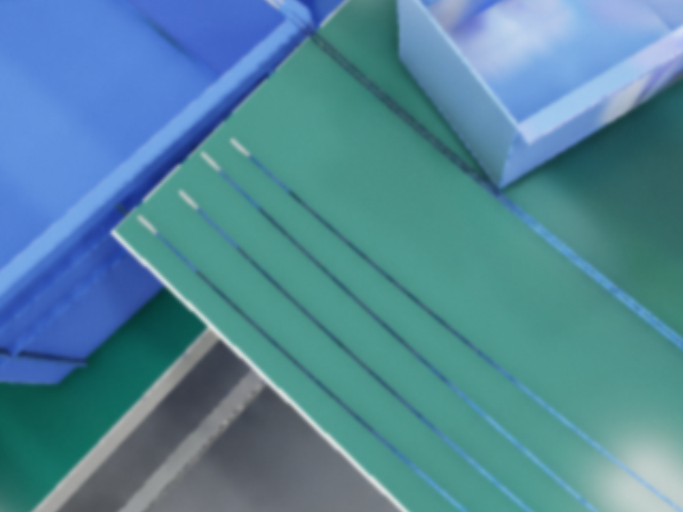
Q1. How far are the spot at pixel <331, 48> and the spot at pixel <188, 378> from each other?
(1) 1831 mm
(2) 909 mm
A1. 2

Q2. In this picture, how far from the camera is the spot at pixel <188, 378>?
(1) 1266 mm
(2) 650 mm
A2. 1

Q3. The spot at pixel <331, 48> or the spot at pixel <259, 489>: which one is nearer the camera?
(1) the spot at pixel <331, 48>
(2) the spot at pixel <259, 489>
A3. 1

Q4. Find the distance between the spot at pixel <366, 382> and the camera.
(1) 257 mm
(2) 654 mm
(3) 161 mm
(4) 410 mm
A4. 4

